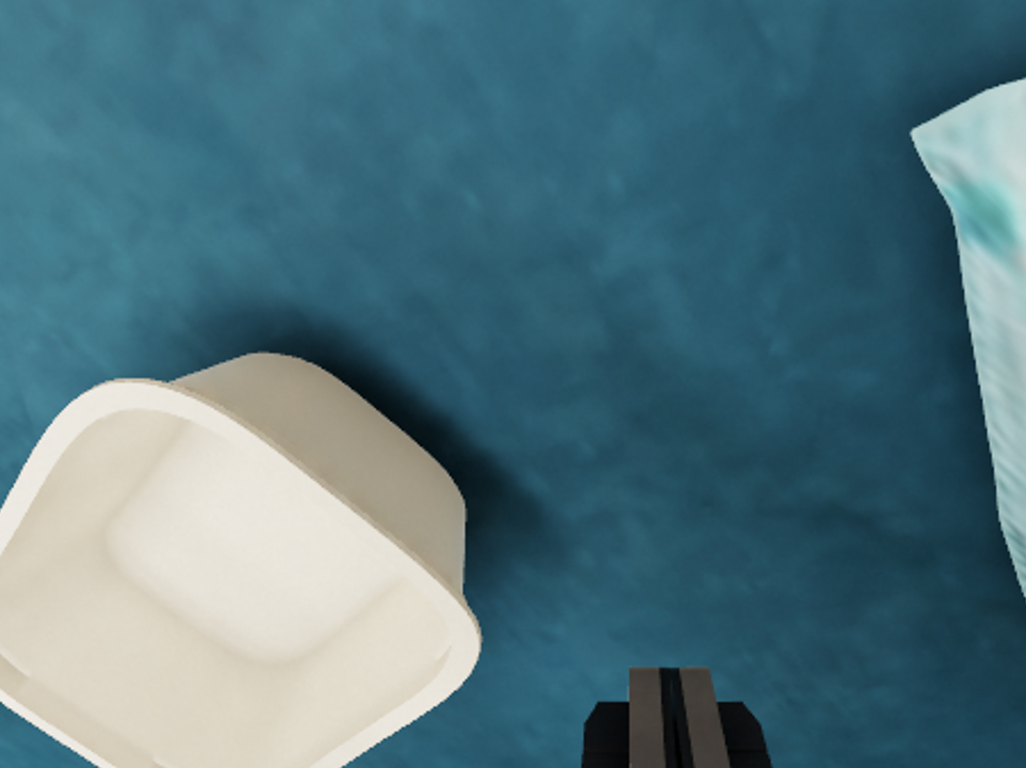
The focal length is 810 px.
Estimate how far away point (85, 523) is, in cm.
27.8
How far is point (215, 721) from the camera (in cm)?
30.5
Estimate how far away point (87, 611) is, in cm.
30.0
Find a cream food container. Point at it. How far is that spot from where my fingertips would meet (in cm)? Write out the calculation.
Where the fingertips would meet: at (670, 744), depth ≈ 13.2 cm
Cream food container: at (231, 511), depth ≈ 28.8 cm
Forward = object depth − fingertip depth = 28.8 − 13.2 = 15.6 cm
Right of the fingertips ≈ -14.5 cm
Down from the fingertips ≈ 0.9 cm
Total distance = √(forward² + right² + down²) = √(15.6² + (-14.5)² + 0.9²) = 21.3 cm
